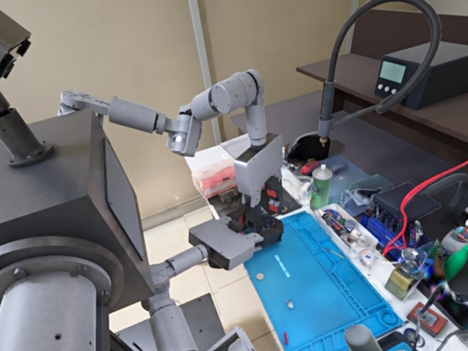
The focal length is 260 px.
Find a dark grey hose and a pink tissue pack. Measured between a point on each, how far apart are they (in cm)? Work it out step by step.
Dark grey hose: pixel (343, 31), depth ≈ 71.8 cm
Pink tissue pack: pixel (221, 176), depth ≈ 111.2 cm
Difference across the image ≈ 50.1 cm
Depth difference = 111.2 - 71.8 = 39.4 cm
Straight-line distance = √(difference across the image² + depth difference²) = √(50.1² + 39.4²) = 63.7 cm
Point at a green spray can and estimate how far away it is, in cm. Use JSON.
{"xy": [316, 194], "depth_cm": 94.0}
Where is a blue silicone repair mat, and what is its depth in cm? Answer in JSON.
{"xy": [311, 273], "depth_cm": 80.8}
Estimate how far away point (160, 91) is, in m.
1.676
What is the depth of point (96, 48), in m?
1.412
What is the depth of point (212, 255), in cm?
71.3
